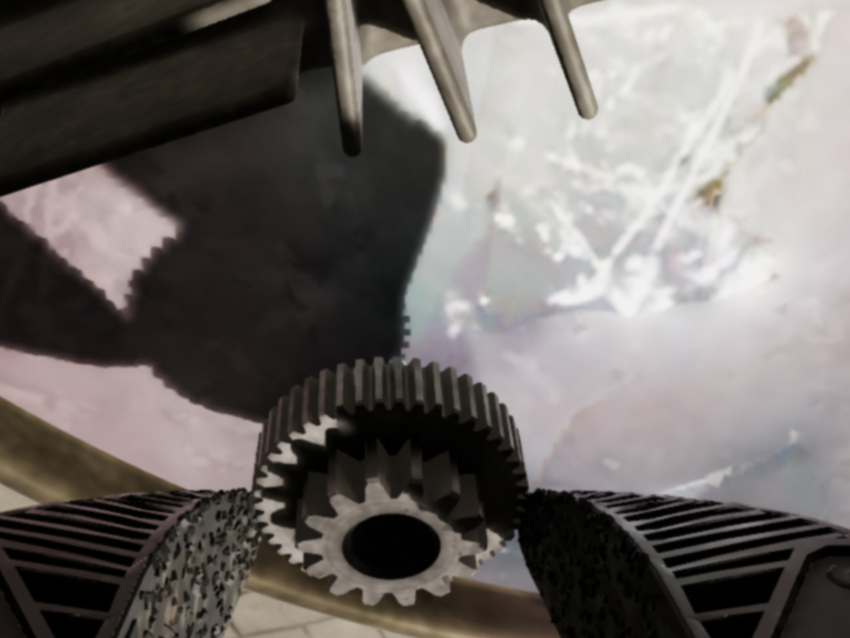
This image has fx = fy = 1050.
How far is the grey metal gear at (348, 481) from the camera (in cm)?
15.2
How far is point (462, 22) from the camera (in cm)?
13.3
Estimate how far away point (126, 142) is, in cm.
11.7
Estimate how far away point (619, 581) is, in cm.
11.8
